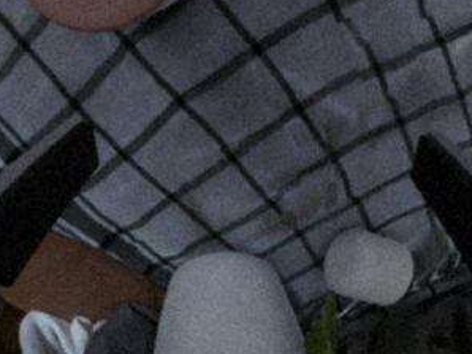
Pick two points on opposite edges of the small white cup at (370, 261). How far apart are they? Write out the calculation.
Actual size ≈ 6.0 cm
Opposite edges: (358, 299), (379, 236)
Size in the image = √((379 − 358)² + (299 − 236)²) = 66 px
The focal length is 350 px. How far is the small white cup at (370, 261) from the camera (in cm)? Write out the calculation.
Distance = focal length × actual size / size in the image = 350 × 6.0 / 66 = 31.8 cm
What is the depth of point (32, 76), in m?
0.19
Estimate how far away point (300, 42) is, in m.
0.21
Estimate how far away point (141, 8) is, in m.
0.09
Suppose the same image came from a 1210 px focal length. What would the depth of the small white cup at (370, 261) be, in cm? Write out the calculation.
Distance = focal length × actual size / size in the image = 1210 × 6.0 / 66 = 110.0 cm
